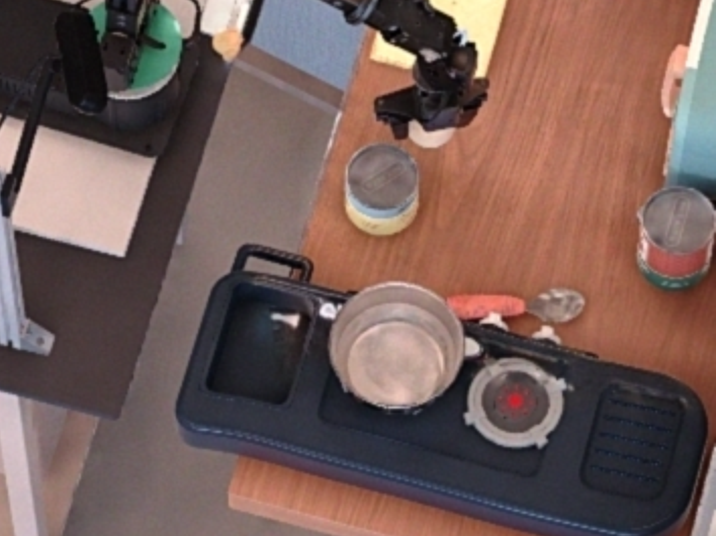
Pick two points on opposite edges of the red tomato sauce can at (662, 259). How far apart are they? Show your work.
Actual size ≈ 6.5 cm
Edge pixels: (637, 256), (709, 266)
Size in the image = √((709 − 637)² + (266 − 256)²) = 73 px
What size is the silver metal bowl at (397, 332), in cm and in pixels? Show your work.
Actual size ≈ 12.0 cm
Edge pixels: (349, 392), (442, 299)
Size in the image = √((442 − 349)² + (392 − 299)²) = 132 px
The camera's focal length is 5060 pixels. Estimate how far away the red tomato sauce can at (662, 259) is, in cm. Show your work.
Distance from the camera = focal length × actual size ÷ size in the image = 5060 × 6.5 ÷ 73 = 450.5 cm
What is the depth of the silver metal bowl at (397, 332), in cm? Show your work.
Distance from the camera = focal length × actual size ÷ size in the image = 5060 × 12.0 ÷ 132 = 460.0 cm
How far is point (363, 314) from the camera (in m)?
4.420
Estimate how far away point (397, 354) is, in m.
4.418
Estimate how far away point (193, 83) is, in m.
4.604
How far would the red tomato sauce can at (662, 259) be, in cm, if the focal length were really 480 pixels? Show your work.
Distance from the camera = focal length × actual size ÷ size in the image = 480 × 6.5 ÷ 73 = 42.7 cm
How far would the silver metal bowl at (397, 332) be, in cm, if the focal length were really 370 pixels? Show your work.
Distance from the camera = focal length × actual size ÷ size in the image = 370 × 12.0 ÷ 132 = 33.6 cm
